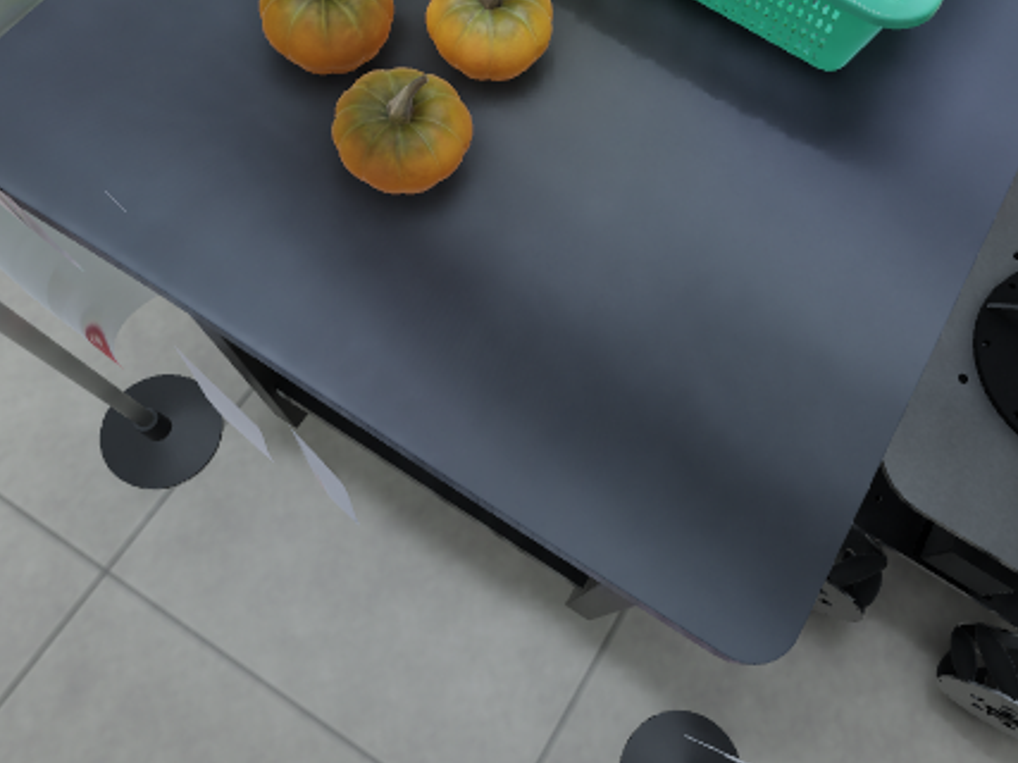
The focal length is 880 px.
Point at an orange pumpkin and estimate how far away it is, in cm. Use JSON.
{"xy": [430, 137], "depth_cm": 50.4}
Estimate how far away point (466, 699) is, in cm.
112.1
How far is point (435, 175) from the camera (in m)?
0.513
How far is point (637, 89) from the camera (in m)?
0.592
